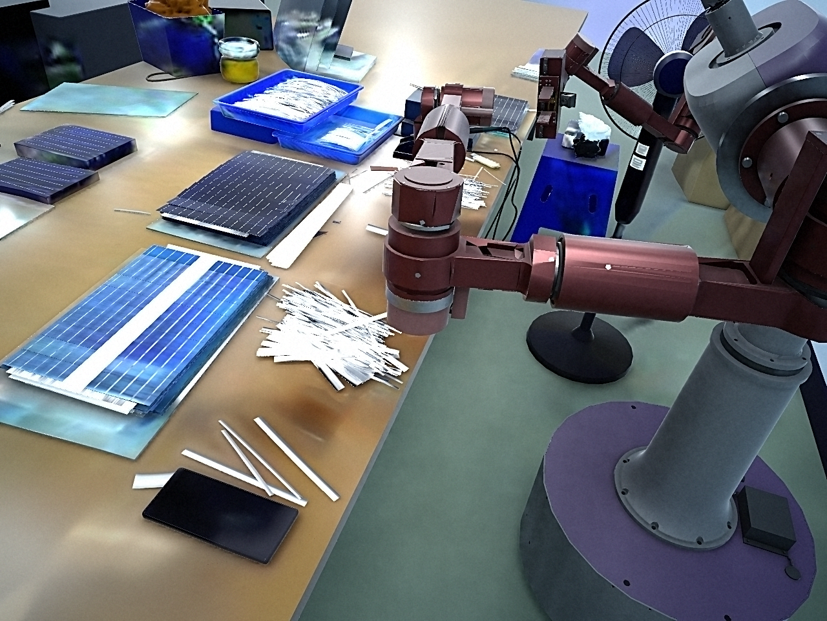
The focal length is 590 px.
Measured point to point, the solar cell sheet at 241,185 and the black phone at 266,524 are 760 millimeters apart.
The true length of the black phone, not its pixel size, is 150 millimeters.
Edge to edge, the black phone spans 69 millimeters.
